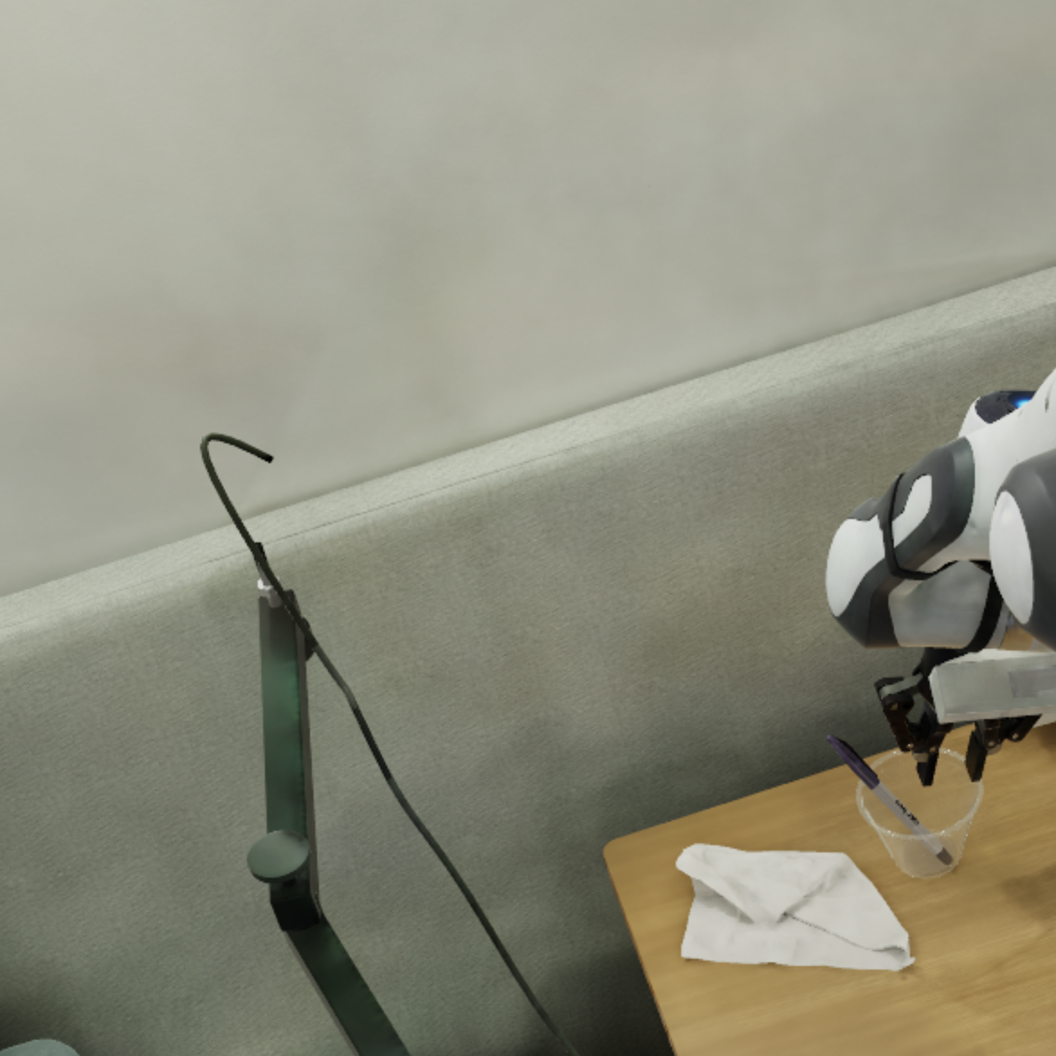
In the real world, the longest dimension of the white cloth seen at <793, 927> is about 16 centimetres.
